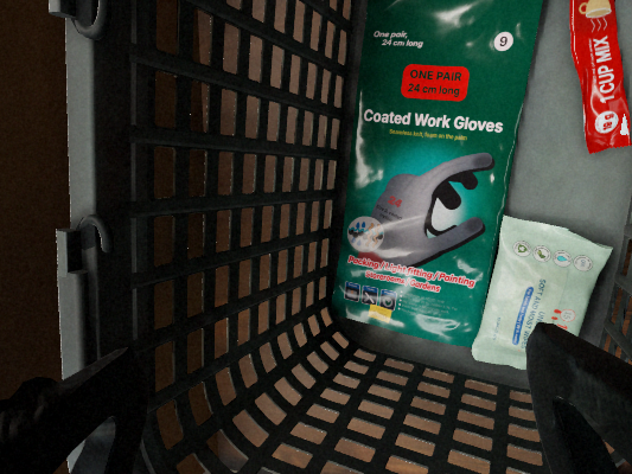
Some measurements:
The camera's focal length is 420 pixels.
How far away does the wet wipes pack located at x=530, y=267 sit from the point where this was shot? [centimeters]

Roughly 31.9 centimeters

please estimate depth for the green glove package located at x=435, y=68
[centimeters]

Roughly 34.3 centimeters

If you measured straight from the wet wipes pack located at x=530, y=267 to point x=546, y=133 with a ruler, what would you get? [centimeters]

Roughly 10.7 centimeters

So is the red sachet located at x=600, y=32 further from the camera than 73 centimeters, would you say?

No

What's the distance to the grey plastic basket located at x=95, y=290 from the camera position? [centimeters]

Roughly 20.1 centimeters

Depth to point x=13, y=64, please. [centimeters]

Roughly 32.7 centimeters

From where this photo was taken, how far away is point x=546, y=133? [centimeters]

Roughly 32.4 centimeters

